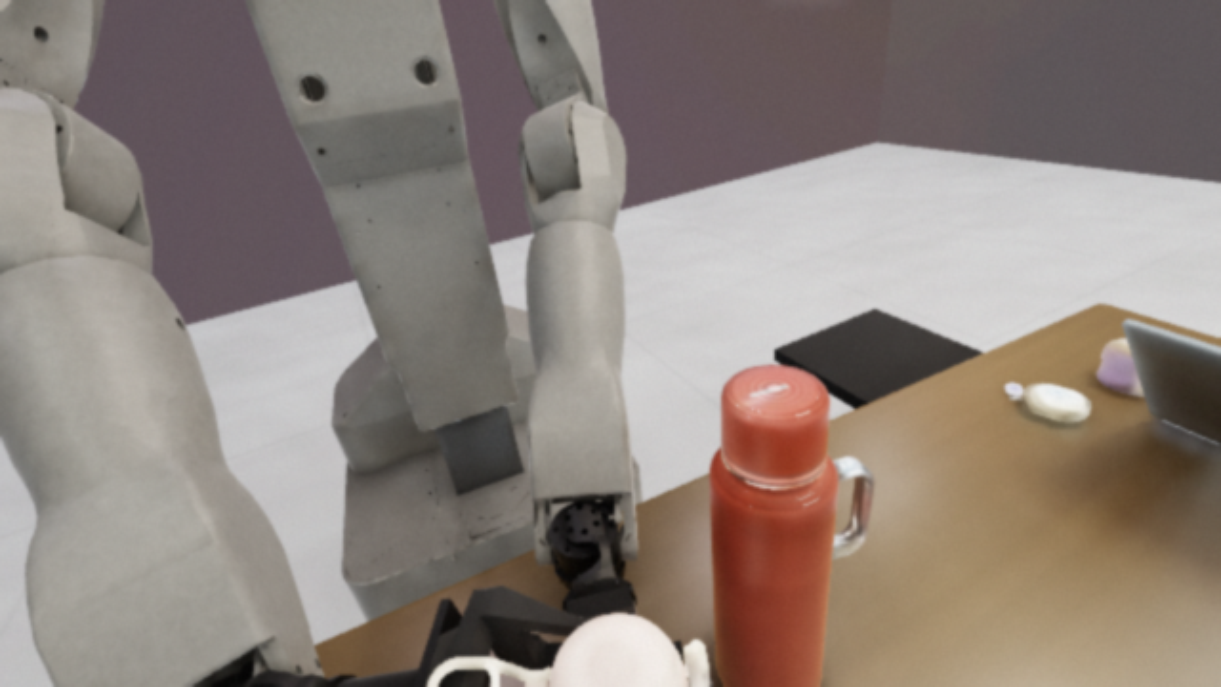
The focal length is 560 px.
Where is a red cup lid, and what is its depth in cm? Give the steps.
Pixel: (771, 418)
Endpoints: (775, 364), (775, 488)
Apparent span = 488 - 364 = 124 px
Physical span ≈ 7.4 cm
Distance = focal length * physical span / apparent span = 560 * 7.4 / 124 = 33.4 cm
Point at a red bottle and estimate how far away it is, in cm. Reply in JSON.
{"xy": [752, 634], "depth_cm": 38.3}
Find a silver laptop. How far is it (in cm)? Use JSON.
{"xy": [1183, 403], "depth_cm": 57.4}
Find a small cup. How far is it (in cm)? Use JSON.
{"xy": [1107, 376], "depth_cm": 70.3}
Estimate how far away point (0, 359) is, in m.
0.321
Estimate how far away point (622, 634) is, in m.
0.266
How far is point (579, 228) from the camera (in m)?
0.571
